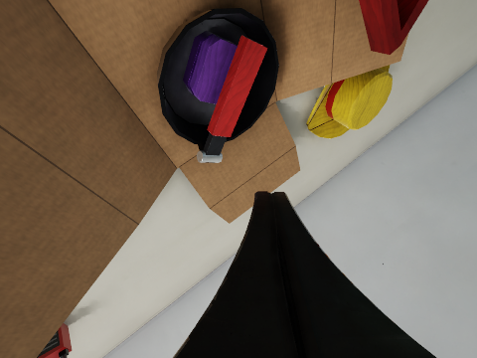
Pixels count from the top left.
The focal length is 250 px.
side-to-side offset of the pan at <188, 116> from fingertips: 58 millimetres left.
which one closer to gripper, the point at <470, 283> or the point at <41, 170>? The point at <41, 170>.
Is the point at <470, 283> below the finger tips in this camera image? Yes.
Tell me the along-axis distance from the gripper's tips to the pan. 126 millimetres.
